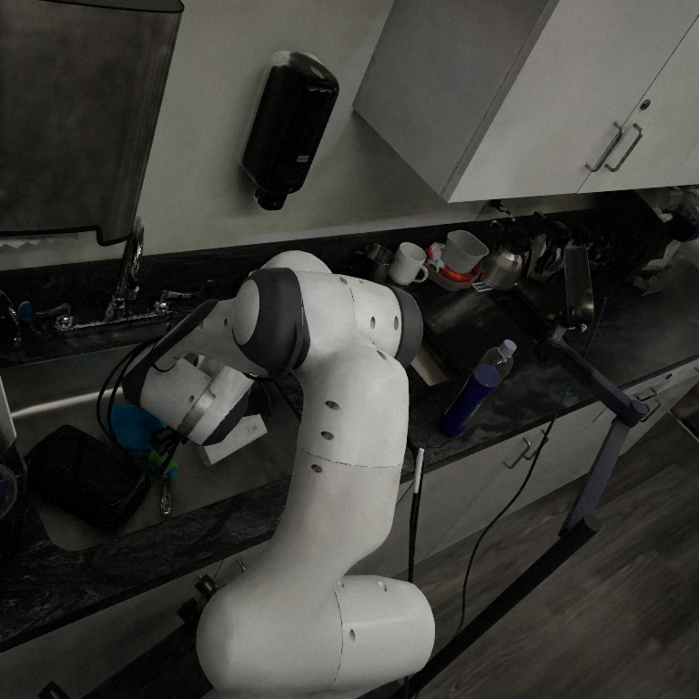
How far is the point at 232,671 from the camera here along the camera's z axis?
0.66 m

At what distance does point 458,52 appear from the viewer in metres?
1.25

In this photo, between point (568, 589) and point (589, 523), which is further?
point (568, 589)

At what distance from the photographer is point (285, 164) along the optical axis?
1.33 m

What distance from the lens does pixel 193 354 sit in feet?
5.17

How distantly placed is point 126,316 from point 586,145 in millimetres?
1007

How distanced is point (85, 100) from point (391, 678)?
2.543ft

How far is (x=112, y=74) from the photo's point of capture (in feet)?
2.94

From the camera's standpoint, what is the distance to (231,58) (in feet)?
4.04

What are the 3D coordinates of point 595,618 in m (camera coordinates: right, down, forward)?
(0.870, 0.950, 2.508)

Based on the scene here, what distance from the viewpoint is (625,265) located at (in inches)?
94.47

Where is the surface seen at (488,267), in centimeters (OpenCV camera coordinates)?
(40.2, -23.9, 205.7)

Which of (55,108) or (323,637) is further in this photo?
(55,108)

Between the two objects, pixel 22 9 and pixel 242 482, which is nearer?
pixel 22 9

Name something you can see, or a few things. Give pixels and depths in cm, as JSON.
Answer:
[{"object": "black tray", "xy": [77, 473], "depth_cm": 128.0}, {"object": "blue dish soap bottle", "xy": [453, 419], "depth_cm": 151.4}, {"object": "steel coffee pot", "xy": [516, 260], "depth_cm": 202.0}, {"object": "wall cupboard door", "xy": [621, 58], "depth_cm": 130.5}, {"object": "cabinet door", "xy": [574, 464], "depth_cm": 254.8}, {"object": "plastic tub", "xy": [472, 251], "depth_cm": 200.8}]

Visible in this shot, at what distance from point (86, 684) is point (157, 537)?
15.67 inches

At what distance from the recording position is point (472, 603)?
2.36m

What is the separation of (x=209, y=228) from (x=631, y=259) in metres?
1.52
